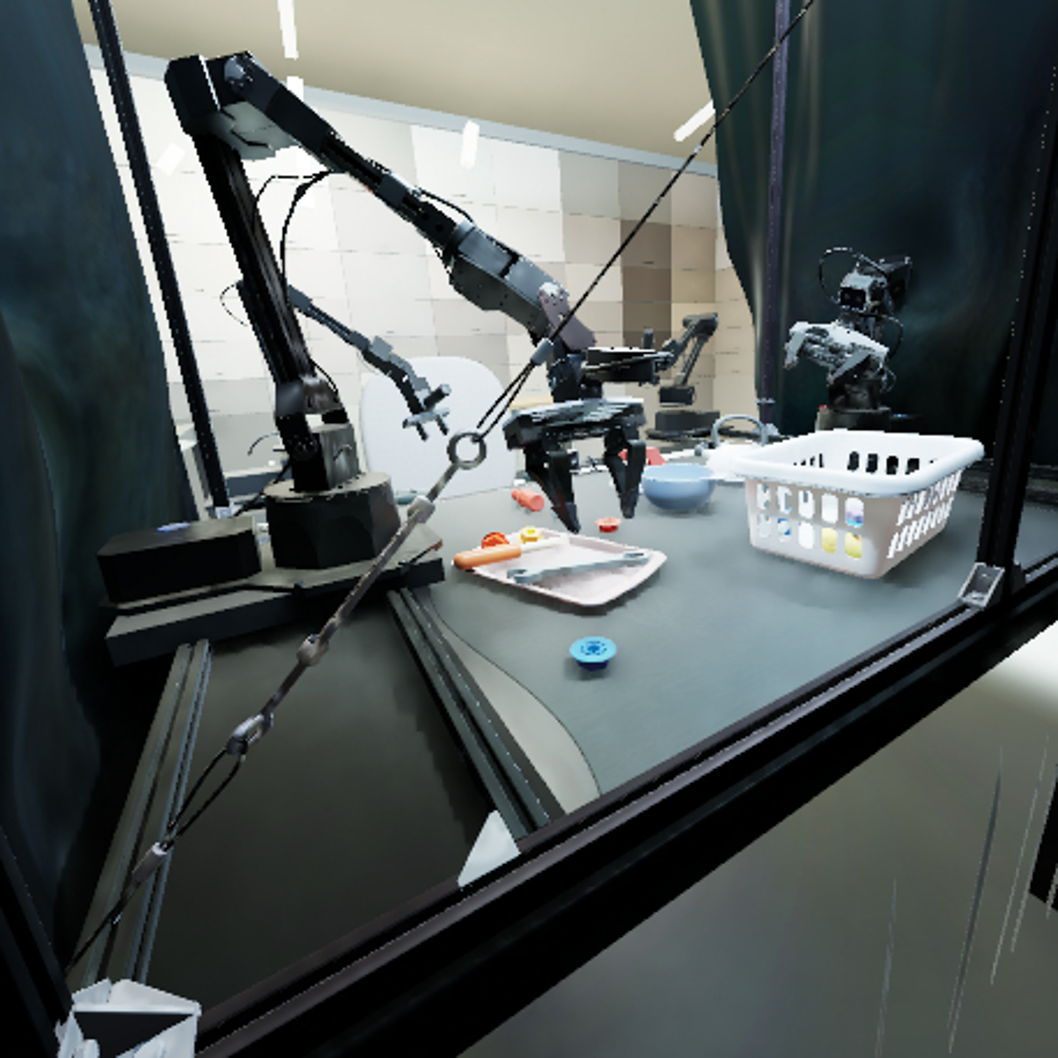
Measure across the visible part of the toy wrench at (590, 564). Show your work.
True span ≈ 16.0 cm
Edges: (507, 577), (649, 555)
Span in pixels = sqrt((649 - 507)^2 + (577 - 555)^2) = 144 px
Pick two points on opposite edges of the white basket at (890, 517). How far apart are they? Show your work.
True span ≈ 25.3 cm
Edges: (745, 496), (948, 509)
Span in pixels = sqrt((948 - 745)^2 + (509 - 496)^2) = 203 px
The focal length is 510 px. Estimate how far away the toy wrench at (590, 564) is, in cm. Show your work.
Distance = focal length * true span / span in pixels = 510 * 16.0 / 144 = 56.7 cm
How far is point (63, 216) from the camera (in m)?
0.490
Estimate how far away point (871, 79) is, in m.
1.010
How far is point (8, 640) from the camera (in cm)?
22.2
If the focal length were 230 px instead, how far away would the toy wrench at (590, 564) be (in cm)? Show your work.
Distance = focal length * true span / span in pixels = 230 * 16.0 / 144 = 25.6 cm
